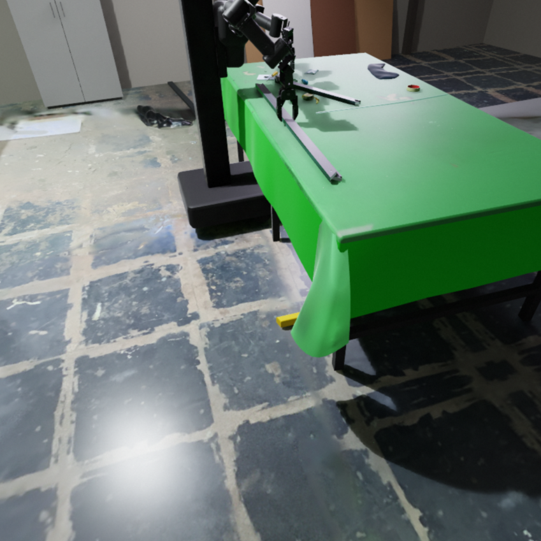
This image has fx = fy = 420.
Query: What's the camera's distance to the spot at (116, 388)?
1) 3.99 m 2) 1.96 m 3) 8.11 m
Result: 2)
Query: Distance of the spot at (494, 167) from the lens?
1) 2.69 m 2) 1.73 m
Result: 2)
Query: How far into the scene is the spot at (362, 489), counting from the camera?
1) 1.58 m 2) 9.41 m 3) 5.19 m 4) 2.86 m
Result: 1)
